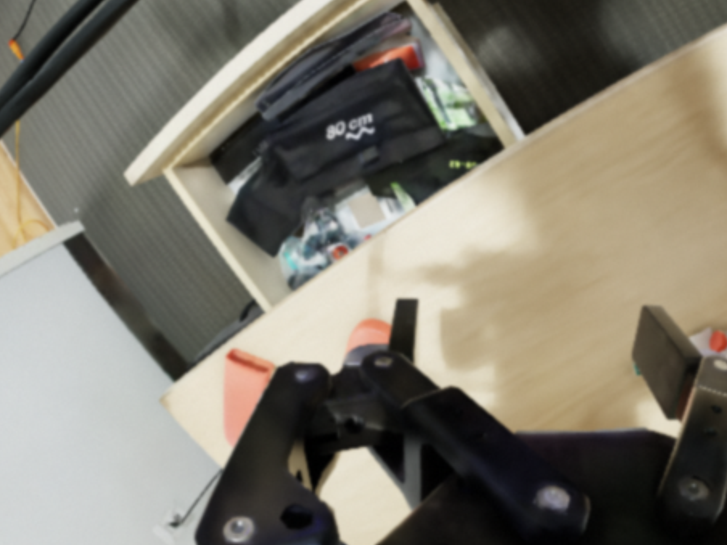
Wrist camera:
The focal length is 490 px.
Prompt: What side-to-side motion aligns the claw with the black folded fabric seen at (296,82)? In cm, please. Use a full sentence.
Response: The left/right gap between the gripper fingers and the black folded fabric measures 17.1 cm to the left.

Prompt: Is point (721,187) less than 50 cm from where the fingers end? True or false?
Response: True

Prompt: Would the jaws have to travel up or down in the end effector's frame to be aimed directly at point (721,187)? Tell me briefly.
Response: Move the gripper up.

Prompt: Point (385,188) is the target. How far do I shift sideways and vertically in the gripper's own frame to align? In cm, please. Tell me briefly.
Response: Go 9.2 cm to the left and 3.3 cm down.

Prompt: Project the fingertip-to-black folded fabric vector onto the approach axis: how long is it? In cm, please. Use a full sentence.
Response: The black folded fabric lies ahead of the gripper tips, along the gripper axis, by 33.0 cm.

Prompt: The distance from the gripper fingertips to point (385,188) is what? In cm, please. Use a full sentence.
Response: The gap between the jaw tips and point (385,188) is about 38.4 cm.

